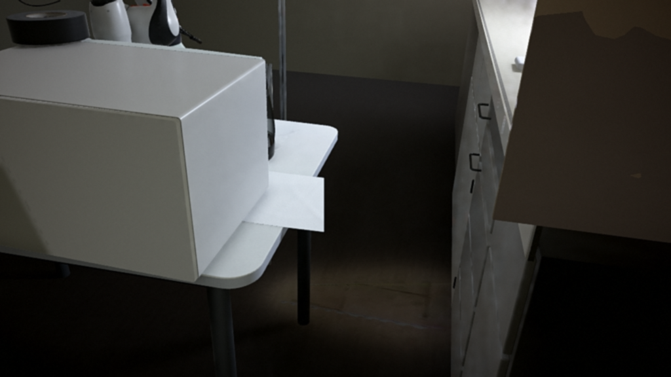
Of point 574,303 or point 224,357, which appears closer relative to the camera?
point 574,303

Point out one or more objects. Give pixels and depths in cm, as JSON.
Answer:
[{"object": "black tape", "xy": [70, 25], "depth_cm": 107.7}]

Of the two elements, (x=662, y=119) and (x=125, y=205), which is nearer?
(x=662, y=119)

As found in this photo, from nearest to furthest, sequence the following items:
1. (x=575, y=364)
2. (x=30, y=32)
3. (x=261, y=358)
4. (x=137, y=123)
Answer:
(x=137, y=123) → (x=575, y=364) → (x=30, y=32) → (x=261, y=358)

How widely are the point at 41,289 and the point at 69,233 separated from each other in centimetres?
130.3

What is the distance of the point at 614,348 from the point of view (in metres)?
0.78

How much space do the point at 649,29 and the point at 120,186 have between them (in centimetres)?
74.4

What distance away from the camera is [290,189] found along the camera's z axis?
118.7cm

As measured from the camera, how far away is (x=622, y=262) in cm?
72.3

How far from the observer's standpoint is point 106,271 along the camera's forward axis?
2.07 m

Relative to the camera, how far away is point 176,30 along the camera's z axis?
1.34 meters

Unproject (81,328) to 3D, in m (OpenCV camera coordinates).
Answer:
(-0.880, 0.487, 1.787)

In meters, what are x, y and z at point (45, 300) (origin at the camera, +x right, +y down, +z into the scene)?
(-1.072, 0.415, 1.906)

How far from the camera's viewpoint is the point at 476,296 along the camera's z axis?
1.25 m

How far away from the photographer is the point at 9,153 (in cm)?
82.9

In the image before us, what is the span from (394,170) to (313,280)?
110.8 centimetres

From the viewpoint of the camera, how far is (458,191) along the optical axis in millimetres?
2244

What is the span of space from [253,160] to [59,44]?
0.48m
